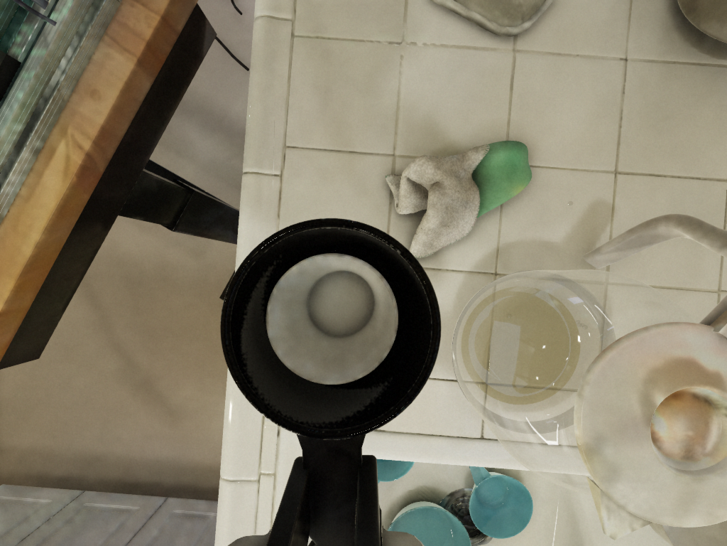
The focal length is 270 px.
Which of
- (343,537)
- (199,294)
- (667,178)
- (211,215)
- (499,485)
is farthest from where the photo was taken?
(199,294)

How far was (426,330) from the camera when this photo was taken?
0.338 ft

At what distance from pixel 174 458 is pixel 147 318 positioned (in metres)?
0.64

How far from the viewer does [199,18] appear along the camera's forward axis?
15.16 inches

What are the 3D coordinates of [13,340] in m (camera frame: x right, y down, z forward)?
(-0.497, 0.096, 0.382)

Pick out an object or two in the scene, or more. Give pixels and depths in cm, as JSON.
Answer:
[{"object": "blue cup", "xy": [507, 506], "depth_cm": 45.6}]

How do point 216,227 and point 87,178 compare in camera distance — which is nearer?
point 87,178

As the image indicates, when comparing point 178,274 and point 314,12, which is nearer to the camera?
point 314,12

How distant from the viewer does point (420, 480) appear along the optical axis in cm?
46.9

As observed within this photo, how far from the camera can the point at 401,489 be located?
0.47 metres

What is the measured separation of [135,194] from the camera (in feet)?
1.48

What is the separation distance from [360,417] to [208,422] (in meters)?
1.44

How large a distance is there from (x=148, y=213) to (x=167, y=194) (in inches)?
1.94

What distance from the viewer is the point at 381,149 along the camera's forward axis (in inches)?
10.74

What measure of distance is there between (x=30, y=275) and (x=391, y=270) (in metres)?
0.50

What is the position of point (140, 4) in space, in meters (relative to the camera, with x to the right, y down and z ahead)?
(-0.277, -0.333, 0.335)

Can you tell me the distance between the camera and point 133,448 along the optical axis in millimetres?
1207

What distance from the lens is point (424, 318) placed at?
0.348 feet
